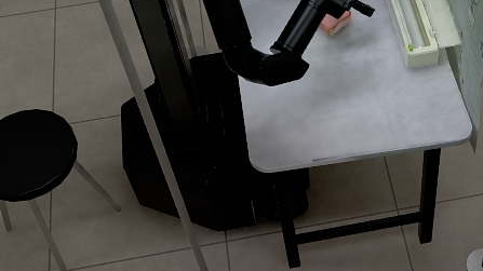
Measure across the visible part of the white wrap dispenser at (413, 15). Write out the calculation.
Actual span ≈ 17.7 cm
Edges: (392, 22), (449, 4)
Span in the image = √((449 - 392)² + (22 - 4)²) = 60 px
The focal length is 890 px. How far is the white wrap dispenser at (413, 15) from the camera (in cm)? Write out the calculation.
Distance from the camera = focal length · actual span / span in the image = 890 · 17.7 / 60 = 262.6 cm
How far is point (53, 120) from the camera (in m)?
2.837
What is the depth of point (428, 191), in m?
2.745
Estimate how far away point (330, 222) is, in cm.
308.9
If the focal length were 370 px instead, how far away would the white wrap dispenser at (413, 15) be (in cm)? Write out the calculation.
Distance from the camera = focal length · actual span / span in the image = 370 · 17.7 / 60 = 109.2 cm
